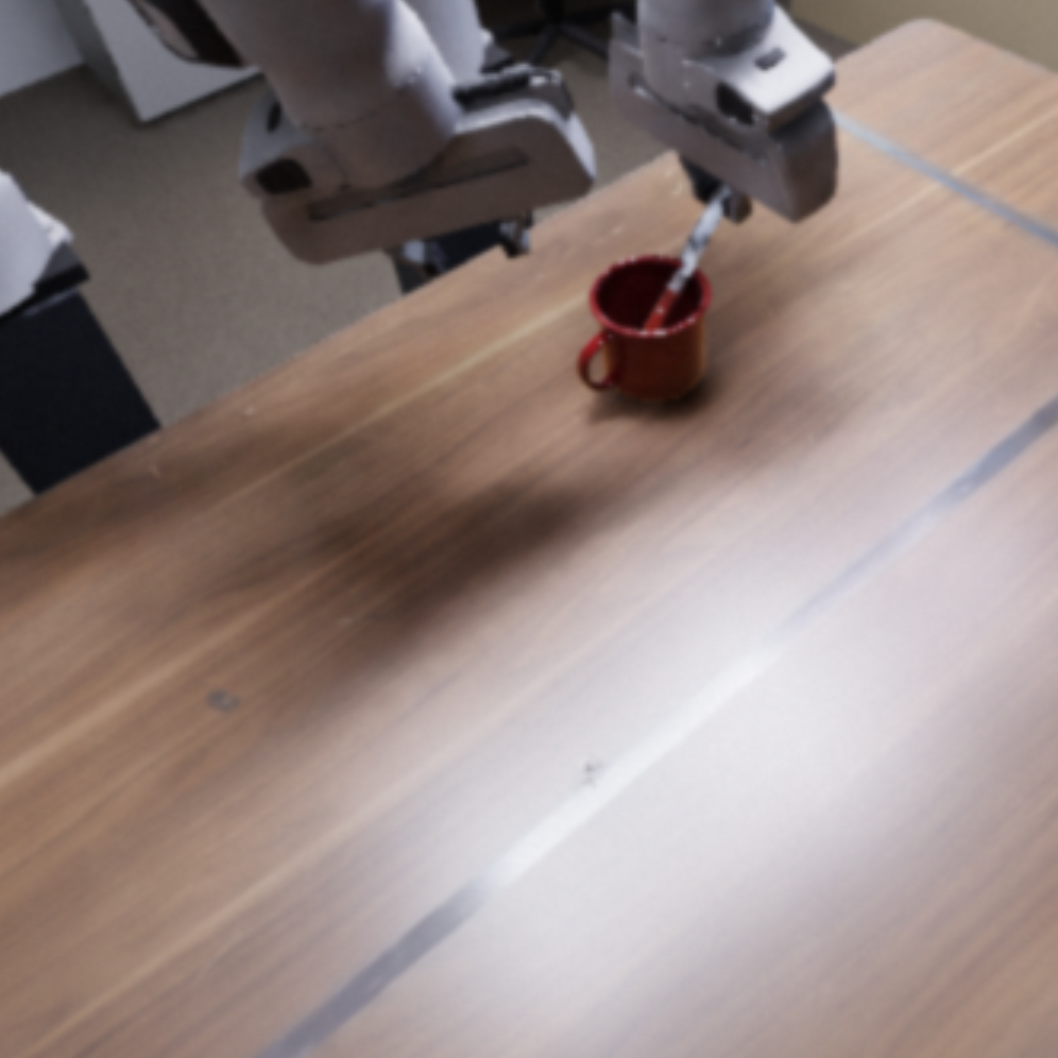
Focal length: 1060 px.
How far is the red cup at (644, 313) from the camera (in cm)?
83.0
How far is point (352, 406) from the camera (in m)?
0.869
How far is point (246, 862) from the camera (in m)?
0.630
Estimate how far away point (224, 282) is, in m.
2.382
